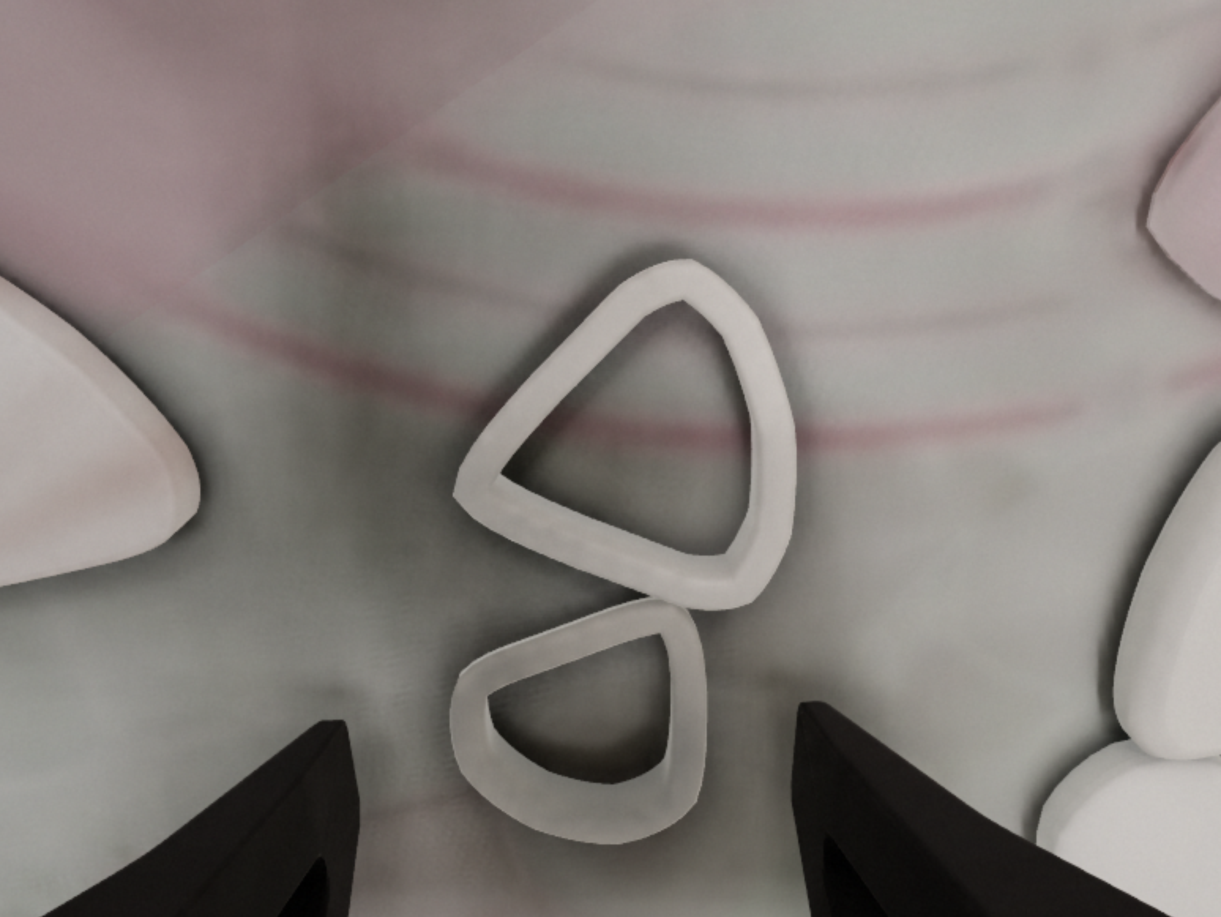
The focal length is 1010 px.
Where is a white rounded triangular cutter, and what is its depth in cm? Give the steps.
Pixel: (549, 384)
Opposite edges: (549, 356), (782, 556)
Span in pixels = sqrt((782 - 549)^2 + (556 - 356)^2) = 307 px
True span: about 3.4 cm
Distance = focal length * true span / span in pixels = 1010 * 3.4 / 307 = 11.2 cm
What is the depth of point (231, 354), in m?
0.112
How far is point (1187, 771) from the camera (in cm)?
12.3
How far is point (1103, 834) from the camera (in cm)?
12.5
